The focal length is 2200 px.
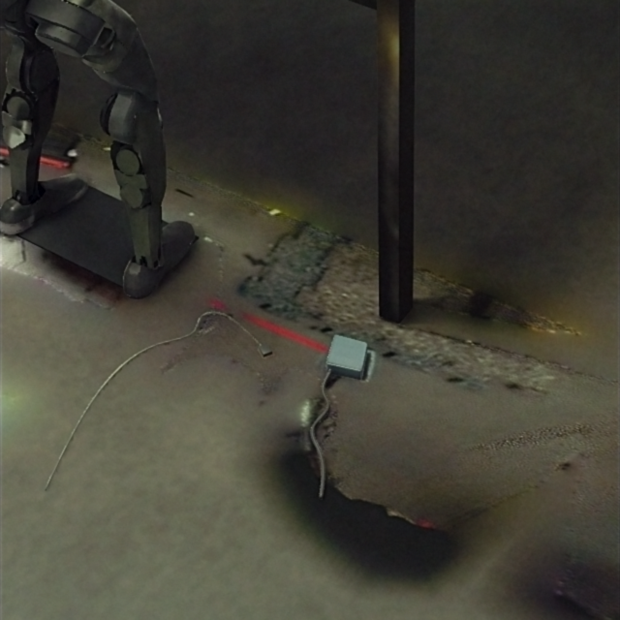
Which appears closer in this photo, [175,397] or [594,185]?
[175,397]

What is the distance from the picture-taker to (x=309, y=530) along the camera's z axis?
3746mm

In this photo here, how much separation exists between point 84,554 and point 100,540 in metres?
0.040

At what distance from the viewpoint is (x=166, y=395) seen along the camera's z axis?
397.8 cm

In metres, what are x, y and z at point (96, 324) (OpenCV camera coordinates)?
(-0.399, 0.026, 4.114)

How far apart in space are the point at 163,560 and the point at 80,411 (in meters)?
0.383

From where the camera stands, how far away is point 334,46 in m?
4.710

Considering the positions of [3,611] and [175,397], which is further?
[175,397]

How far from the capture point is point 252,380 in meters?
4.002

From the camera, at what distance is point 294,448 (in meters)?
3.882

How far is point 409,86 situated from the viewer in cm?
374.4

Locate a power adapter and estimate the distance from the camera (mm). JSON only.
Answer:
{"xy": [344, 353], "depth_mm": 4014}

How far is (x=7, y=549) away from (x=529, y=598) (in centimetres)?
88.2

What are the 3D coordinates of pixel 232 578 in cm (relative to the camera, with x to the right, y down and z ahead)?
(-13.0, 44.8, 367.3)

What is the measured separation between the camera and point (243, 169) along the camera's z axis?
442.5 centimetres

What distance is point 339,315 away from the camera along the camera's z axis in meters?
4.119

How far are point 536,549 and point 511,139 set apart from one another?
107.4 centimetres

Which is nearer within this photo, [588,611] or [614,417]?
[588,611]
